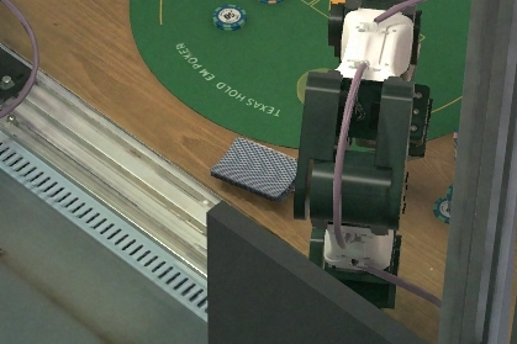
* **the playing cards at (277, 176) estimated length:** 0.08 metres
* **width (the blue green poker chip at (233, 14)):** 0.04 metres
